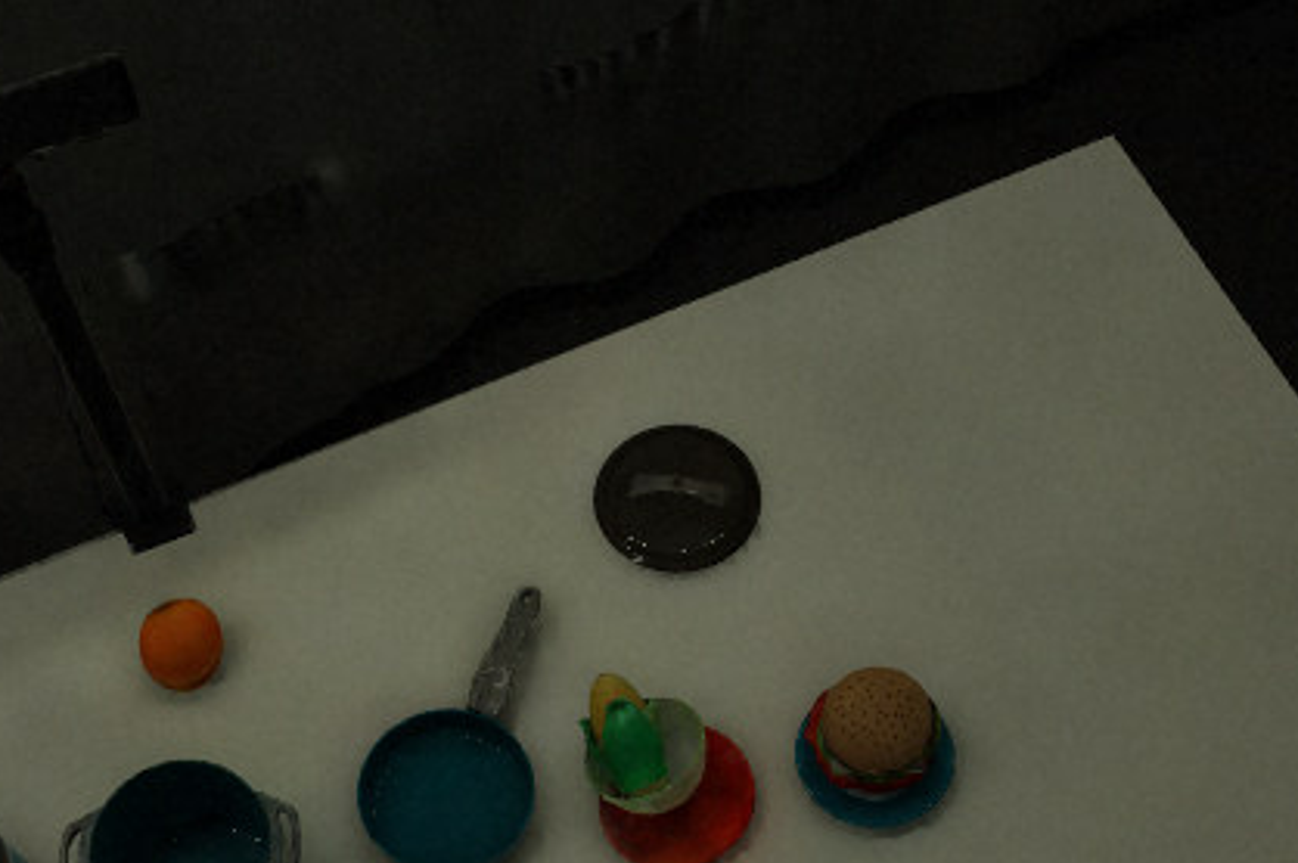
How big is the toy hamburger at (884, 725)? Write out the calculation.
Actual span: about 8.0 cm
Endpoints: (822, 767), (928, 697)
Span in the image = sqrt((928 - 822)^2 + (767 - 697)^2) = 127 px
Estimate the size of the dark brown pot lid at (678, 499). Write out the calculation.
Actual span: about 11.2 cm
Endpoints: (593, 499), (760, 499)
Span in the image = 760 - 593 = 167 px
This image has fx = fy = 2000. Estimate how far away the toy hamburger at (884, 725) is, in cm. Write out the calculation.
Distance from the camera = focal length * actual span / span in the image = 2000 * 8.0 / 127 = 126.0 cm
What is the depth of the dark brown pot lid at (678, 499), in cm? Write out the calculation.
Distance from the camera = focal length * actual span / span in the image = 2000 * 11.2 / 167 = 134.1 cm
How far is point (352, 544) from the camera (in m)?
1.38
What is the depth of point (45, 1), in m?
1.59
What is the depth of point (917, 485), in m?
1.35
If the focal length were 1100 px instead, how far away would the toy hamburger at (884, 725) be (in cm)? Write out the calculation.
Distance from the camera = focal length * actual span / span in the image = 1100 * 8.0 / 127 = 69.3 cm
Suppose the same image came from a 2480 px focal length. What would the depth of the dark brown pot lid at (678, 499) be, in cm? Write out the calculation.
Distance from the camera = focal length * actual span / span in the image = 2480 * 11.2 / 167 = 166.3 cm
